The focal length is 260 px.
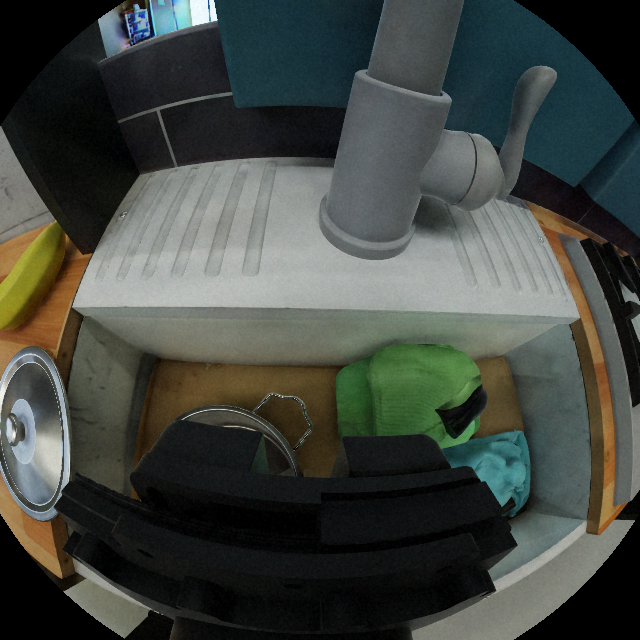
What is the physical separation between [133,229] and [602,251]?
361mm

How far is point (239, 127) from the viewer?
0.126 meters

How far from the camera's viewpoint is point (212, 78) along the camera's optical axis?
91 millimetres

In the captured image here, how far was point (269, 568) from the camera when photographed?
19 mm

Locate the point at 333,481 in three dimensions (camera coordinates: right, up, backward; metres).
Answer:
(0.002, -0.024, -0.033)

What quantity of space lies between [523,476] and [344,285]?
19.2cm

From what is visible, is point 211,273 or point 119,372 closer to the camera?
point 211,273

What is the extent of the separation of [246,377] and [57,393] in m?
0.137

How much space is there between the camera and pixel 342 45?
6.2 centimetres

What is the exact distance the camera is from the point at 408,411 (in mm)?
128

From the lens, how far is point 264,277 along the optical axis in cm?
10.9

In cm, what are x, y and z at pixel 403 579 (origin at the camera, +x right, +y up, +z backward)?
(1.1, -3.4, -2.0)

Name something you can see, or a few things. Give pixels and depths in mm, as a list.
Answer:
- gray faucet handle [490,171]: 72 mm
- yellow banana [43,259]: 86 mm

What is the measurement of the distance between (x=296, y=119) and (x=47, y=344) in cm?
19.8

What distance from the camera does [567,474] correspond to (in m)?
0.101

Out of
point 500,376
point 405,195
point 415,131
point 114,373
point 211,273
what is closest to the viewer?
point 415,131

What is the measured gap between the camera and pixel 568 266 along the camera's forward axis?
0.442 feet

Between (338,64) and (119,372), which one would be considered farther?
(119,372)
